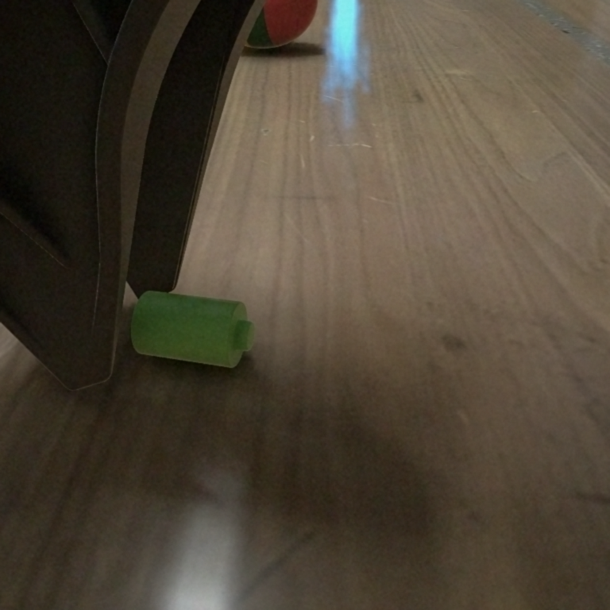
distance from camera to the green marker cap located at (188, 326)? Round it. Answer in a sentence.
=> It's roughly 6 inches from the lens.
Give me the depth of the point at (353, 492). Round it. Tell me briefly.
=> Somewhere near 5 inches.
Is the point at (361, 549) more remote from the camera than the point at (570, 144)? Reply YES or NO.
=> NO
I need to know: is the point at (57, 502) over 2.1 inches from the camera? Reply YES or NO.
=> YES
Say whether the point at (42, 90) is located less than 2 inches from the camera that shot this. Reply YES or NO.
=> NO
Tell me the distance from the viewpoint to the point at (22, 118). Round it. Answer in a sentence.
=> The camera is 5 inches from the point at (22, 118).
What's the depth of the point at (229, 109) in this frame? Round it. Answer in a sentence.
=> The camera is 13 inches from the point at (229, 109).
